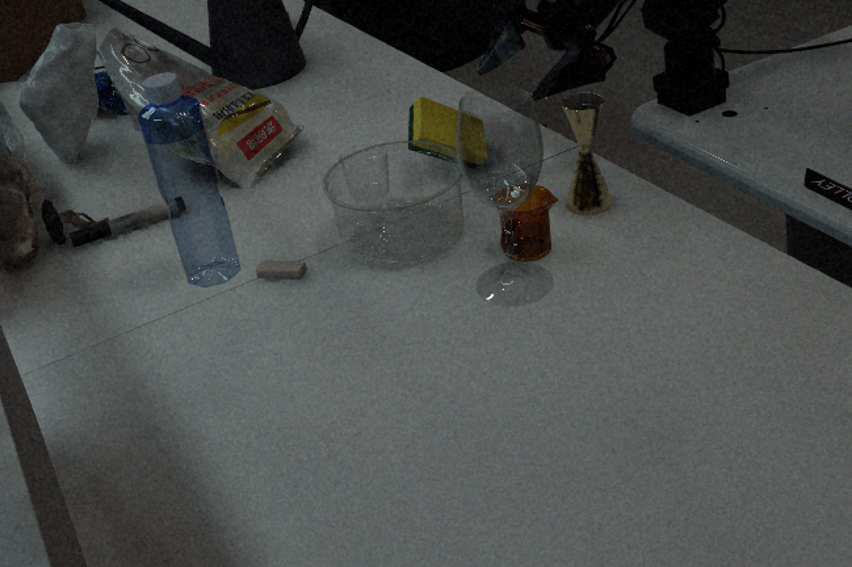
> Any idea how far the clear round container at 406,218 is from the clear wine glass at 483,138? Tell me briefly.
About 17 centimetres.
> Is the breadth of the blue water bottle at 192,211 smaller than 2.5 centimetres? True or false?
false
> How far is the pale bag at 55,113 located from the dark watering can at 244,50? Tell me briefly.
~31 centimetres
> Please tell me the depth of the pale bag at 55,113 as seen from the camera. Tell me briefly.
About 137 centimetres from the camera.
